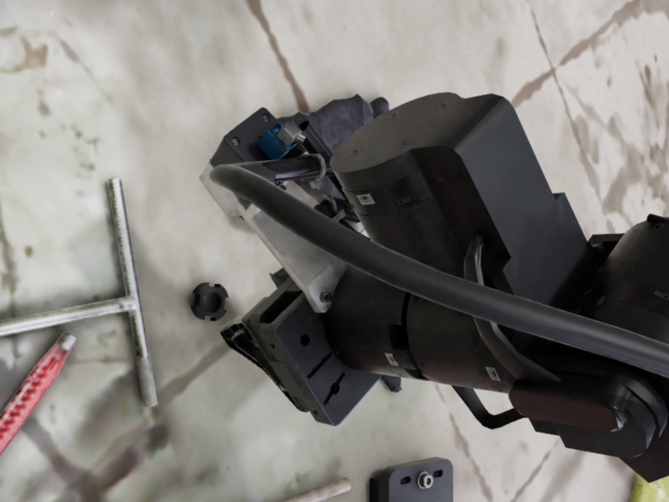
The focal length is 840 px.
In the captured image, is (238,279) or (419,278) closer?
(419,278)

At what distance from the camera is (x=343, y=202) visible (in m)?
0.397

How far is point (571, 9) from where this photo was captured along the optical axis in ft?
2.676

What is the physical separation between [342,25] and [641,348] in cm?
43.8

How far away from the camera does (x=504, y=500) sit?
731 mm

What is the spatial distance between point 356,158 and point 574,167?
541 millimetres

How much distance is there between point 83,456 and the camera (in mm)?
485

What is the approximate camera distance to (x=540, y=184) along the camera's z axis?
316 mm

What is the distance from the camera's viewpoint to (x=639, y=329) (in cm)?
27.6

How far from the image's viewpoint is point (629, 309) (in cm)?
28.3

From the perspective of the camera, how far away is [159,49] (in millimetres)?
524

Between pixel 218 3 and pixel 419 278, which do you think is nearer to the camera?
pixel 419 278

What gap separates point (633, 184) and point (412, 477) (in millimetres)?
431

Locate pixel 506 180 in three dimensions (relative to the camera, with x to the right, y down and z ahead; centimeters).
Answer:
(6.2, -2.5, 30.3)

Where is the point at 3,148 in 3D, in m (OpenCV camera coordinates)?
(-0.180, -0.056, 0.460)

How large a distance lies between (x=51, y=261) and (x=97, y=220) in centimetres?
3.6

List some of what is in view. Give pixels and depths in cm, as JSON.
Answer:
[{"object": "red screwdriver", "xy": [40, 385], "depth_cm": 45.7}, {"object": "black lugged ring", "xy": [220, 299], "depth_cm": 54.1}, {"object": "metal bar", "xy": [345, 483], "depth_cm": 60.1}]

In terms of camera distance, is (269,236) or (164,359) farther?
(164,359)
